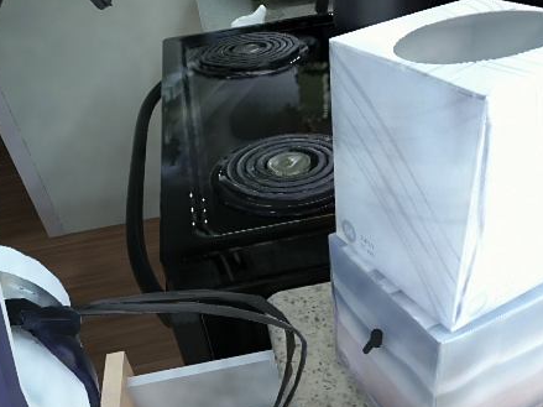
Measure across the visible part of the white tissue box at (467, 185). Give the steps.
Real span ≈ 17.6 cm
Opposite edges: (440, 322), (504, 1)
Apparent span = √((504 - 440)² + (322 - 1)²) = 327 px
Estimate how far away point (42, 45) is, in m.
1.777
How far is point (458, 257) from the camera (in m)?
0.248
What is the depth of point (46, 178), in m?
2.067
